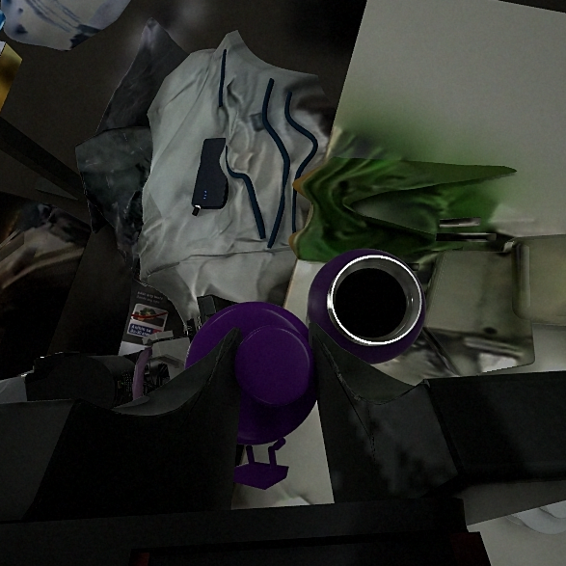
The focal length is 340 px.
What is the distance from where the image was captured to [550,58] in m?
0.57

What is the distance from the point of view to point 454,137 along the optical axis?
555 millimetres

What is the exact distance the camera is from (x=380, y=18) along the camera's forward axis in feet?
1.97

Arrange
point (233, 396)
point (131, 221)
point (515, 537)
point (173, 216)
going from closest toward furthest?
point (233, 396)
point (515, 537)
point (173, 216)
point (131, 221)

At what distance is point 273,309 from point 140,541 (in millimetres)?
133

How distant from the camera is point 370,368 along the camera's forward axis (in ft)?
0.30

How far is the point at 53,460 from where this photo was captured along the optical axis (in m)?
0.03

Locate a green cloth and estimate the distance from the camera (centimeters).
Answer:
[336, 183], 52.5 centimeters

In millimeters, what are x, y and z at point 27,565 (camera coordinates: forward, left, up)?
(27, 21, -23)

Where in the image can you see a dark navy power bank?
(217,198)

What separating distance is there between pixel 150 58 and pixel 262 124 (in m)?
0.77

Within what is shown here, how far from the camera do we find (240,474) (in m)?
0.18

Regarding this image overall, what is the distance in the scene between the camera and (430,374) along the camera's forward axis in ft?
1.62

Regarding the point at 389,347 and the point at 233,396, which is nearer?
the point at 233,396

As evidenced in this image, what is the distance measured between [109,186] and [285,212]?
547mm

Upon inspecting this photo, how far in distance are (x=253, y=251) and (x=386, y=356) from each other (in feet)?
1.28

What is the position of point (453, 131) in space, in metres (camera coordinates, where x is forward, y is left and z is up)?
(0.557, -0.279, 0.247)

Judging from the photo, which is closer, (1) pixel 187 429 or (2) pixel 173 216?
(1) pixel 187 429

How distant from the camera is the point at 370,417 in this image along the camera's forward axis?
0.06 meters
